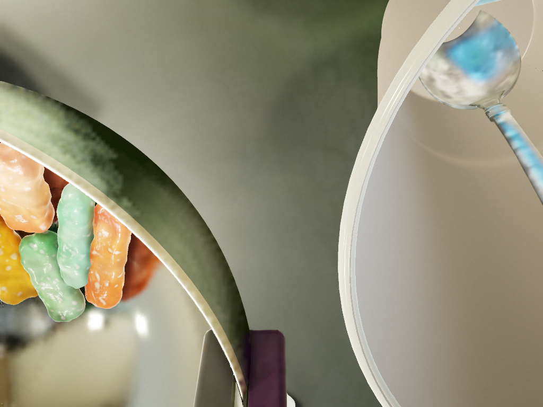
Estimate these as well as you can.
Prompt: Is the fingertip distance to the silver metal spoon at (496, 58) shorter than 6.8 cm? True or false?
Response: false

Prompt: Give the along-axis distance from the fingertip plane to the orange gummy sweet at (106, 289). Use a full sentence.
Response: Looking down the gripper's axis, the fingertips are behind the orange gummy sweet at (106, 289) by 4 cm.

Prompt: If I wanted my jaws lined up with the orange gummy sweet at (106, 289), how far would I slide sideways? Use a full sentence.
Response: The side offset from the fingertips to the orange gummy sweet at (106, 289) works out to 4 cm left.

